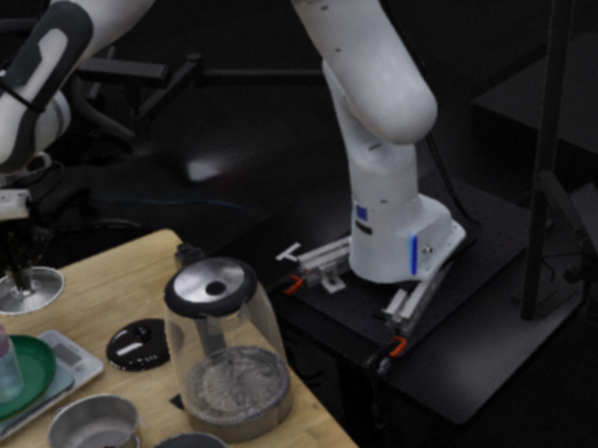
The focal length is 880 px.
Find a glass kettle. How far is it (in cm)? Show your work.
Location: (244, 381)
Opposite edges: (201, 249), (249, 441)
Span in pixels = √((249 - 201)² + (441 - 249)²) = 198 px
Actual span ≈ 27.5 cm
Depth = focal length × actual span / span in pixels = 880 × 27.5 / 198 = 122.2 cm
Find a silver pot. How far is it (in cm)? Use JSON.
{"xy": [82, 426], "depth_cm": 125.3}
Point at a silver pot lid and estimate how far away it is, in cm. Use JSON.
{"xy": [0, 300], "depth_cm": 137.6}
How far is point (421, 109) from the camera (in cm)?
125.2
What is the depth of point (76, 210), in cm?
314.4
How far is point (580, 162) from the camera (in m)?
1.775
